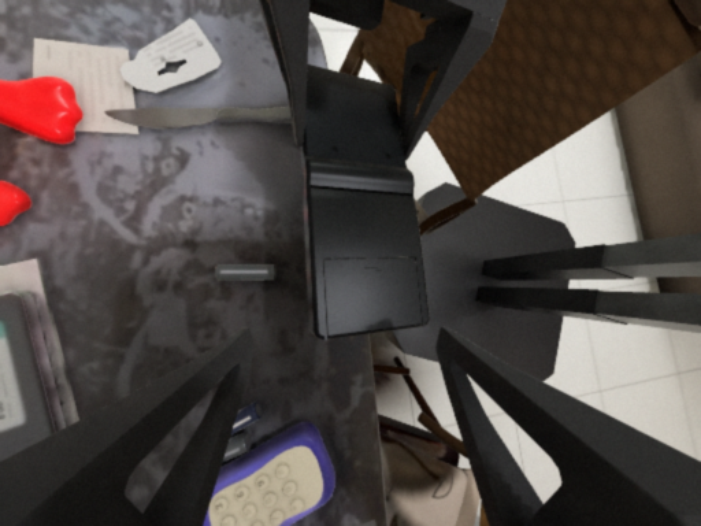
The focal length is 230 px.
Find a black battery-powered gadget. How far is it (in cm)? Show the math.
Position in the image: (345, 173)
Edges: (302, 203), (413, 198)
Apparent span = sqrt((413 - 302)^2 + (203 - 198)^2) = 111 px
True span: about 7.5 cm
Depth = focal length * true span / apparent span = 230 * 7.5 / 111 = 15.5 cm
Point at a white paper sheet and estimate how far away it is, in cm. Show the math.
Position in the image: (93, 84)
Edges: (83, 131), (88, 45)
Apparent span = sqrt((88 - 83)^2 + (131 - 45)^2) = 86 px
True span: about 8.2 cm
Depth = focal length * true span / apparent span = 230 * 8.2 / 86 = 21.9 cm
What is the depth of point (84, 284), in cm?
19.8
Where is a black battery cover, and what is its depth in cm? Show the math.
Position in the image: (351, 292)
Edges: (367, 257), (374, 329)
Apparent span = sqrt((374 - 367)^2 + (329 - 257)^2) = 72 px
True span: about 4.3 cm
Depth = focal length * true span / apparent span = 230 * 4.3 / 72 = 13.7 cm
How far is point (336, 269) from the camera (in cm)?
13.3
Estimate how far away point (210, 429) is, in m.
0.082
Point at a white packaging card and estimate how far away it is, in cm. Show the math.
Position in the image: (170, 47)
Edges: (134, 87), (208, 40)
Apparent span = sqrt((208 - 134)^2 + (87 - 40)^2) = 88 px
True span: about 8.1 cm
Depth = focal length * true span / apparent span = 230 * 8.1 / 88 = 21.2 cm
